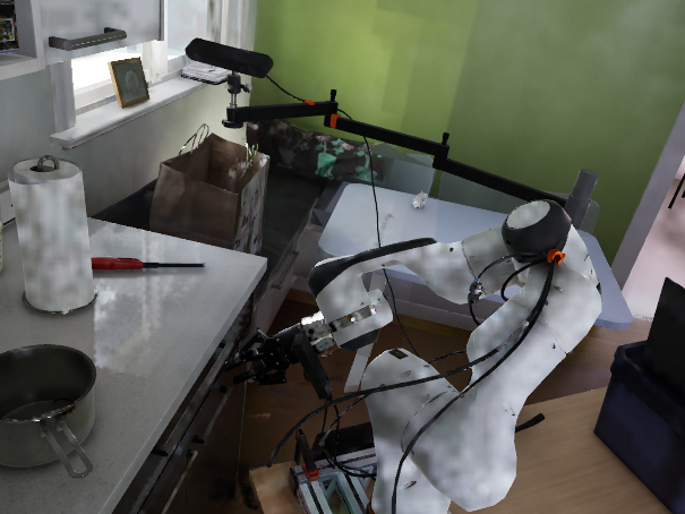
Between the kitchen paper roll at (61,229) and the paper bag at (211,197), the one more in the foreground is the kitchen paper roll.
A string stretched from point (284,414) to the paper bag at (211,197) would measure 1028mm.
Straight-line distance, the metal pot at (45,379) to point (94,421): 110mm.
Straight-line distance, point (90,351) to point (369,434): 579mm.
